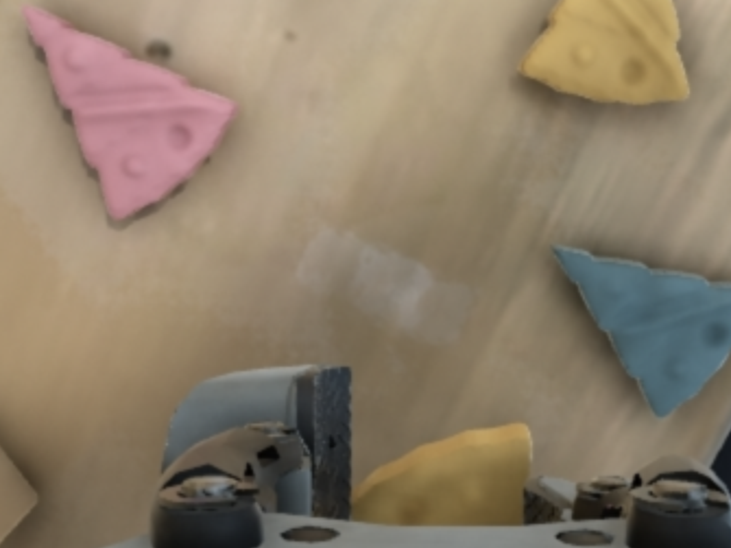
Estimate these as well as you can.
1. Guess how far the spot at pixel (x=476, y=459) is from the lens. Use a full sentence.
Measured from the camera, the spot at pixel (x=476, y=459) is 15.4 cm away.
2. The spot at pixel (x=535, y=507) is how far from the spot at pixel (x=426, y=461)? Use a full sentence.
The distance of the spot at pixel (x=426, y=461) from the spot at pixel (x=535, y=507) is about 2.3 cm.
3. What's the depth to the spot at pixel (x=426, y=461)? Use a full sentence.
The camera sees the spot at pixel (x=426, y=461) at a depth of 15.6 cm.
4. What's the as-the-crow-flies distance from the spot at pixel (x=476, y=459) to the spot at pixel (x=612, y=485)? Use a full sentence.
The vector from the spot at pixel (x=476, y=459) to the spot at pixel (x=612, y=485) has a length of 4.6 cm.
